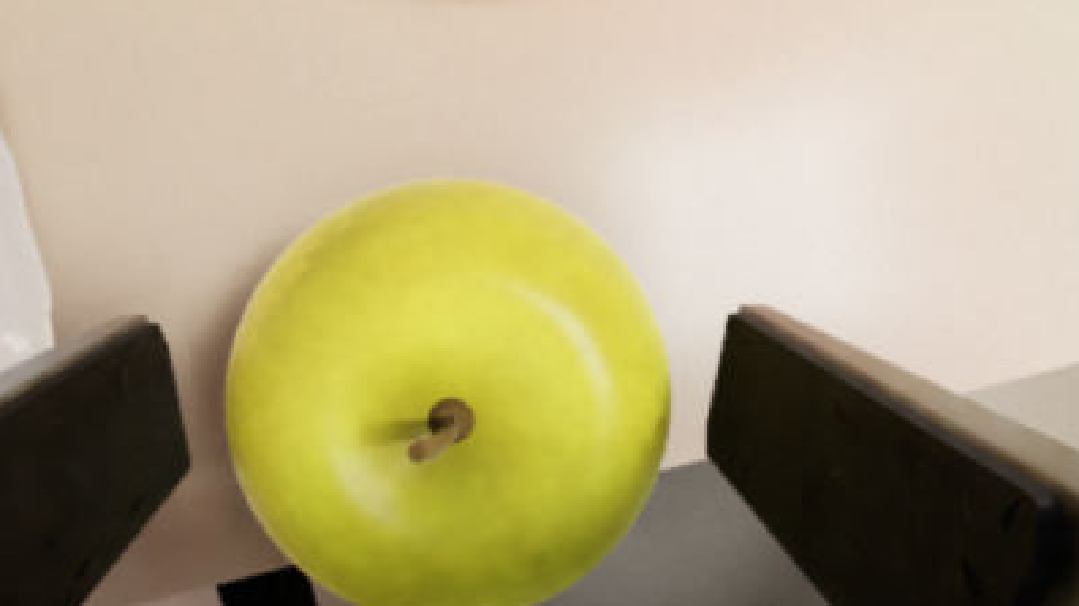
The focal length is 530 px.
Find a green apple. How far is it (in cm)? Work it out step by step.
Position in the image: (390, 349)
Endpoints: (225, 400), (670, 400)
Span in the image = 670 - 225 = 445 px
Real span ≈ 5.5 cm
Distance = focal length × real span / span in the image = 530 × 5.5 / 445 = 6.6 cm
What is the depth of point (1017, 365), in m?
0.121
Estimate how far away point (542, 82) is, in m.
0.111
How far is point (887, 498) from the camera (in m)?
0.049
